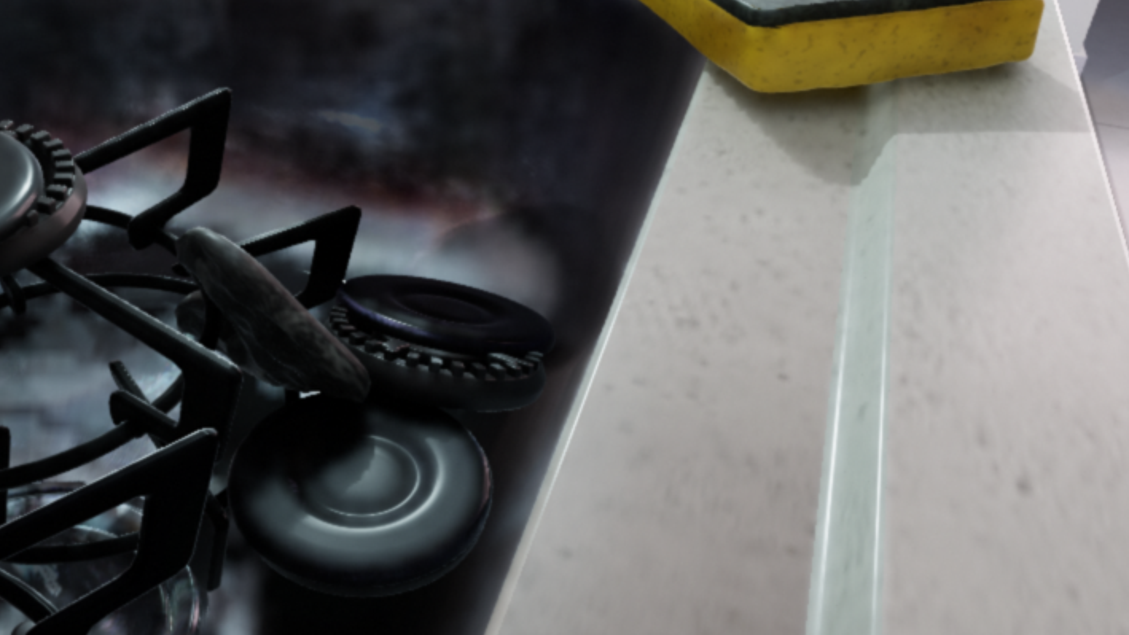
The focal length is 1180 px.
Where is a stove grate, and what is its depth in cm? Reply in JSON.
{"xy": [131, 416], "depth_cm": 30.6}
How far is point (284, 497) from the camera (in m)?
0.318
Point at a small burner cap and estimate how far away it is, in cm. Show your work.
Location: (432, 500)
Edges: (228, 487), (492, 487)
Apparent span = 492 - 228 = 264 px
Actual span ≈ 7.2 cm
Depth = focal length * actual span / apparent span = 1180 * 7.2 / 264 = 32.2 cm
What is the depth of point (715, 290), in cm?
22.3
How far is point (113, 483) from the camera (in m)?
0.240
